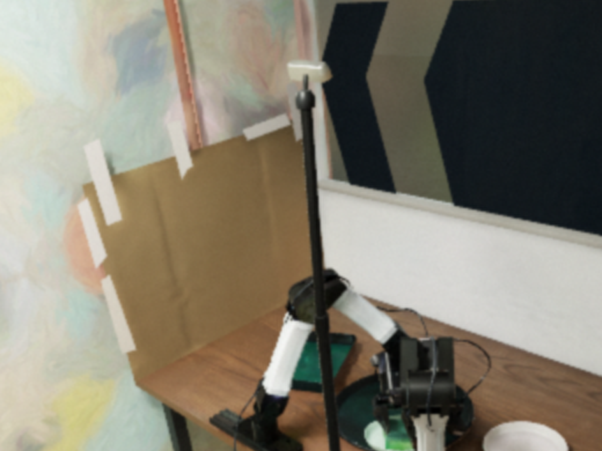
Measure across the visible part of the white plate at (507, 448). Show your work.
Real size ≈ 18.3 cm
Opposite edges: (484, 447), (566, 447)
Size in pixels = 566 - 484 = 82 px
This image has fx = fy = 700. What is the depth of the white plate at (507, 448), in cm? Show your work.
Depth = focal length * real size / size in pixels = 700 * 18.3 / 82 = 156.2 cm
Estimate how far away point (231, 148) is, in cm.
207.8
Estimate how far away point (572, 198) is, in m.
1.76
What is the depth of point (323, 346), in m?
1.36
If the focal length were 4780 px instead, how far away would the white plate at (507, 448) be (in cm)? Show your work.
Depth = focal length * real size / size in pixels = 4780 * 18.3 / 82 = 1066.8 cm
